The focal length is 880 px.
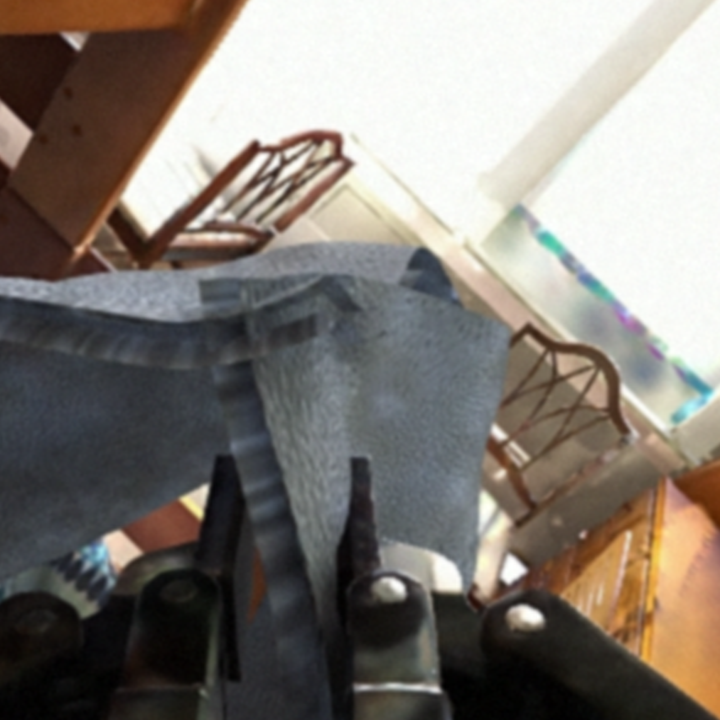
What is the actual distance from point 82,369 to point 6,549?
0.332ft

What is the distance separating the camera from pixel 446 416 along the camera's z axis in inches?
10.15

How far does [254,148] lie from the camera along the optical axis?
2084 millimetres

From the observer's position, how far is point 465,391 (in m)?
0.260

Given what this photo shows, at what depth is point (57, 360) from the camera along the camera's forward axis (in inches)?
9.85

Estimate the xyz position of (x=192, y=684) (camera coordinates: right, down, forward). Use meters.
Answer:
(-0.021, 0.040, 0.108)

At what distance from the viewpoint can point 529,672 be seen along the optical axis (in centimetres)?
11.4

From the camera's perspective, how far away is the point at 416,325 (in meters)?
0.226

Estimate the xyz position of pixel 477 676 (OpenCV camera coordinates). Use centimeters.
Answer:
(1.6, 4.3, 11.9)

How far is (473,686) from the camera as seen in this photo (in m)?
0.120

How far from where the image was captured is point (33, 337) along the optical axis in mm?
131

